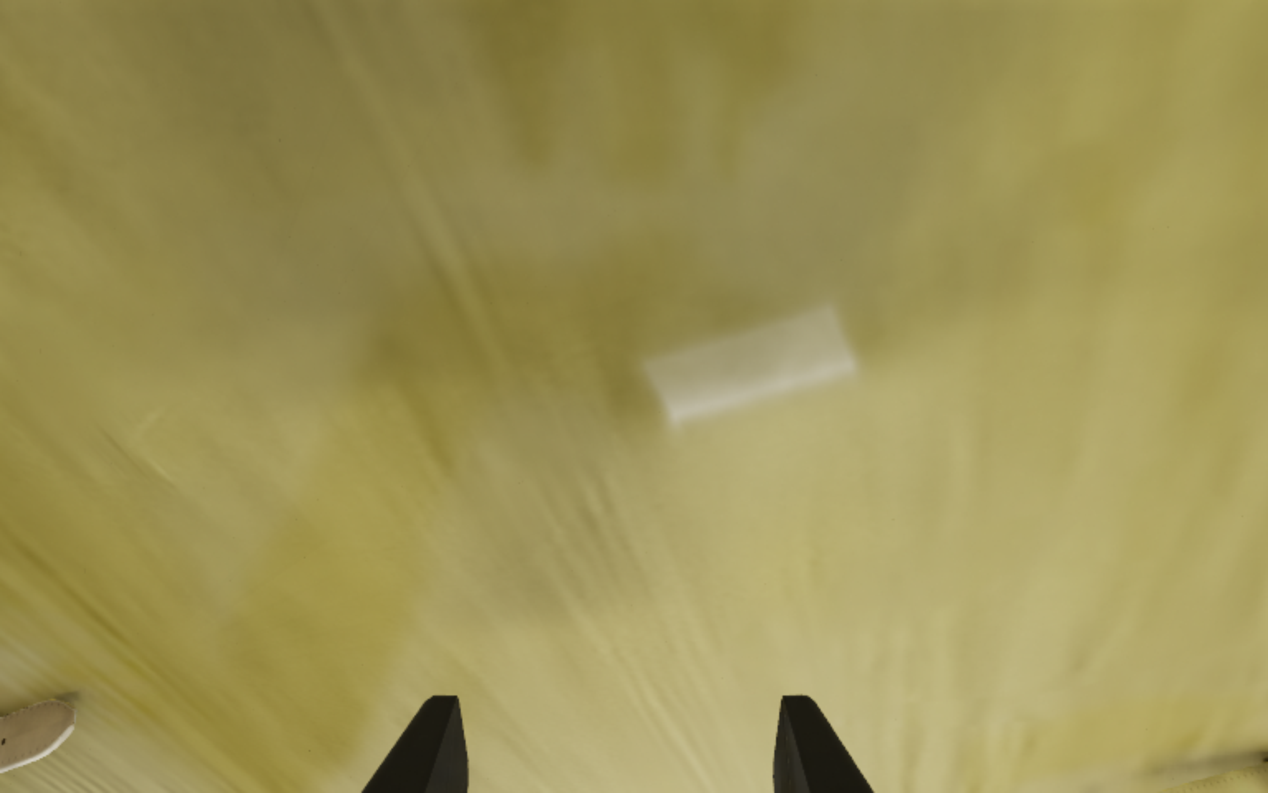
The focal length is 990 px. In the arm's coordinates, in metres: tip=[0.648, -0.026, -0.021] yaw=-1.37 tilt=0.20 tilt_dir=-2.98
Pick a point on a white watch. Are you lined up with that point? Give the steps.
White watch: at (27, 732)
Where the gripper would land: (627, 364)
Offset right in the picture ≈ -0.141 m
Offset up in the picture ≈ -0.113 m
Picture right, in the arm's axes = (cos(yaw), sin(yaw)) = (cos(-1.37), sin(-1.37)) = (0.199, -0.980)
Picture up, in the arm's axes = (-sin(yaw), cos(yaw)) = (0.980, 0.199)
Move = offset right × picture right + offset up × picture up = -0.141 × (0.199, -0.980) + (-0.113) × (0.980, 0.199) = (-0.139, 0.116) m
Target = tip + move = (0.648, -0.026) + (-0.139, 0.116) = (0.509, 0.090) m
Length of the move = √((-0.139)² + 0.116²) = 0.181 m
Lined up (within 0.02 m)? 0.181 ≥ 0.02, so no
